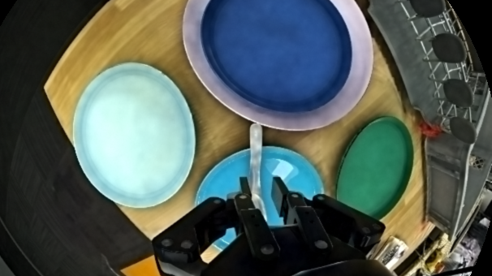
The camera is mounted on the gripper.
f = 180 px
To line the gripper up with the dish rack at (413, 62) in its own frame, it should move 27.3cm right and 17.7cm up.
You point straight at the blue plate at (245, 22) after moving 0.8cm left and 17.7cm up.
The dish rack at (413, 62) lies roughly 32.7cm from the fingertips.
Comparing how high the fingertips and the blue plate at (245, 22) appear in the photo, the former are lower.
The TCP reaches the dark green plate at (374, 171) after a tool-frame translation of 20.3cm right, 1.2cm down and 5.4cm forward.
